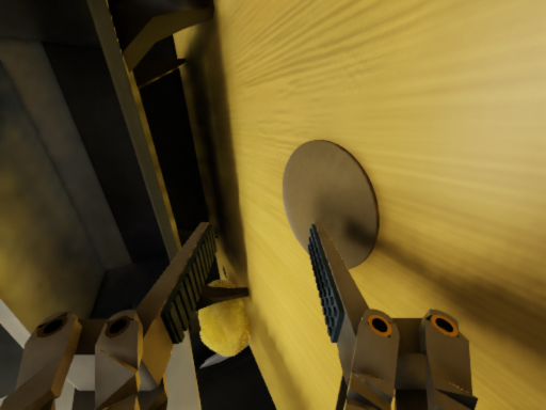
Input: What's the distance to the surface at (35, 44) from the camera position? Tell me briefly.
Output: It's roughly 34.3 cm from the lens.
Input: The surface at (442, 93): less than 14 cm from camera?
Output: yes
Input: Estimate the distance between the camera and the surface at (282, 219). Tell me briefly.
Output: About 21.3 cm.
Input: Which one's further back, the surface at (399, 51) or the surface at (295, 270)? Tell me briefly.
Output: The surface at (295, 270) is further away.
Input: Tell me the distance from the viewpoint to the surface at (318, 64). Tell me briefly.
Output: Around 12.2 cm.
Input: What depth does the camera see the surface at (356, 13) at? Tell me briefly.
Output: It's 9.5 cm away.
